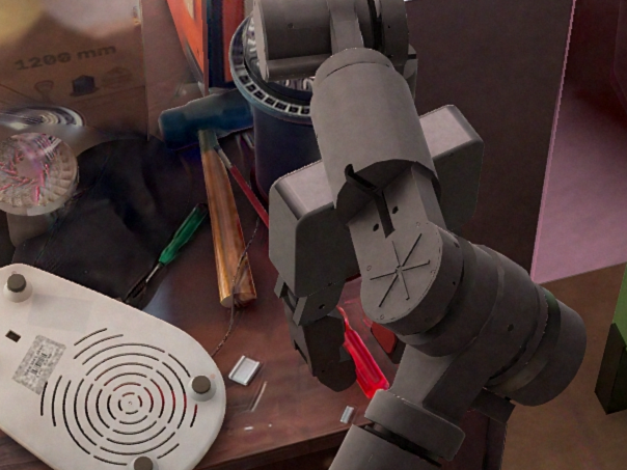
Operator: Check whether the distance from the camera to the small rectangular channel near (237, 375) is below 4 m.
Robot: Yes
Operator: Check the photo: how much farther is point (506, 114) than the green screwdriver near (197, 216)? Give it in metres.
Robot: 0.57 m
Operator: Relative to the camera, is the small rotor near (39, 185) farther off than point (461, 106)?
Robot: No
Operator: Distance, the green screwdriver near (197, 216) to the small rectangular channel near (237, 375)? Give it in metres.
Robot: 0.18 m
